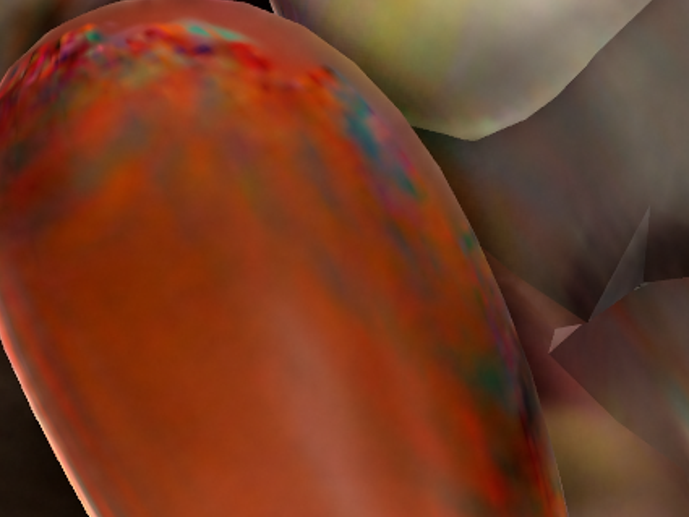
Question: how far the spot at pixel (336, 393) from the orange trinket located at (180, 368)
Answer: 0.9 cm

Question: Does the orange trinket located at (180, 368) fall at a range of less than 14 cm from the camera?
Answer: Yes

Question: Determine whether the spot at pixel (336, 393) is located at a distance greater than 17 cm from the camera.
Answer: No

